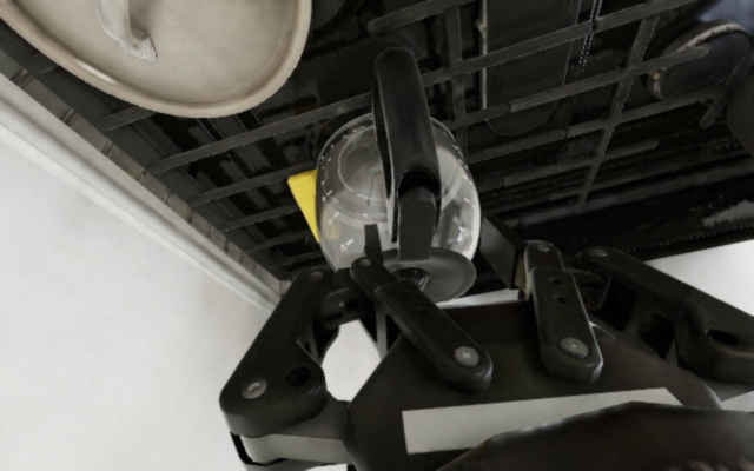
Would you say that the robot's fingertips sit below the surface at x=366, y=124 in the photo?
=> yes
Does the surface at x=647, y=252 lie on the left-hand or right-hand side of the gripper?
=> right
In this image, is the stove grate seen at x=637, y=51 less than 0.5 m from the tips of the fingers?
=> yes
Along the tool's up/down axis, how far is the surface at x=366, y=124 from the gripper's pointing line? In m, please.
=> 0.044 m up
